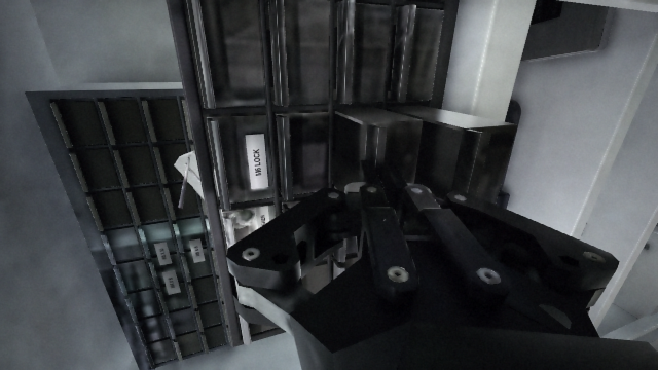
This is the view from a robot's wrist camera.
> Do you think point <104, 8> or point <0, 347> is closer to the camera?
point <0, 347>
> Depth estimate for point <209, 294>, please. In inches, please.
19.3
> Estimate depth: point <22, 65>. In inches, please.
14.3
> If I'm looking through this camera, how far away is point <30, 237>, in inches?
13.3
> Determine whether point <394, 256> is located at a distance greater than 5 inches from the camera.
no
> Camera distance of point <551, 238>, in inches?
3.9
